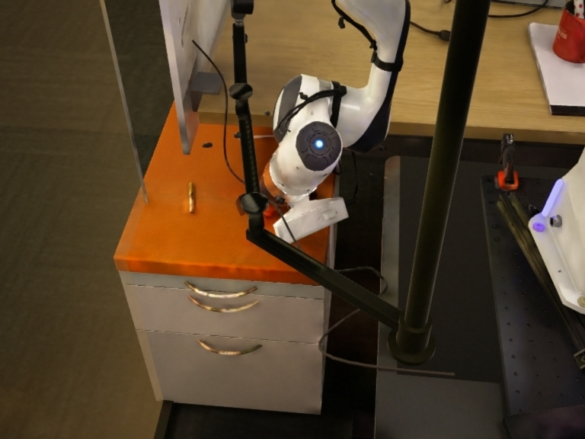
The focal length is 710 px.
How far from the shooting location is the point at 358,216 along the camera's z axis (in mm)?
2154

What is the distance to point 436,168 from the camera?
0.679 m

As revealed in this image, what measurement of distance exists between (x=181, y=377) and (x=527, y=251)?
0.910 meters

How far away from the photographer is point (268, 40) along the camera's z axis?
1432 mm

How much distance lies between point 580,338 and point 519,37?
0.774 m

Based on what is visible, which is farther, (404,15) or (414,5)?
(414,5)

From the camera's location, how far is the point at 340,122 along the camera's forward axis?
42.79 inches

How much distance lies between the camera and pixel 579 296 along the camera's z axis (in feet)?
2.888

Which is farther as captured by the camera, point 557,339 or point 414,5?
point 414,5

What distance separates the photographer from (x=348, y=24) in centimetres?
147.4

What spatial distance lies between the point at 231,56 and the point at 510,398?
0.858 metres

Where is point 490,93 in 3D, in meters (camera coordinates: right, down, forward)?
(0.369, -0.235, 1.302)

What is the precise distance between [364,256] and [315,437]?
579 millimetres

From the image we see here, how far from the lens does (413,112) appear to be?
4.145 feet

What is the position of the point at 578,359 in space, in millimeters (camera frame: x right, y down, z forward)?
(359, 176, 874)

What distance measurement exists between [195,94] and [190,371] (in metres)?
0.639

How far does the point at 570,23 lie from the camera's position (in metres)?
1.310

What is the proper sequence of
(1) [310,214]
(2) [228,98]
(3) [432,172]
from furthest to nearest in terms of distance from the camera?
(2) [228,98] > (1) [310,214] > (3) [432,172]

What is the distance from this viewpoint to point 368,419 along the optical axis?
1.627 metres

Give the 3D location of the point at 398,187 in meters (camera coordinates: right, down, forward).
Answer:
(0.169, -0.051, 1.118)

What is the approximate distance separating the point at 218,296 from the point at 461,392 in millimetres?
590

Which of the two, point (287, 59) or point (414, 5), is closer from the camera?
point (287, 59)

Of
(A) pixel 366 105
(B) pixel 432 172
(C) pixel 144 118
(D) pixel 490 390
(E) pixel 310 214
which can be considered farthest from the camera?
(C) pixel 144 118
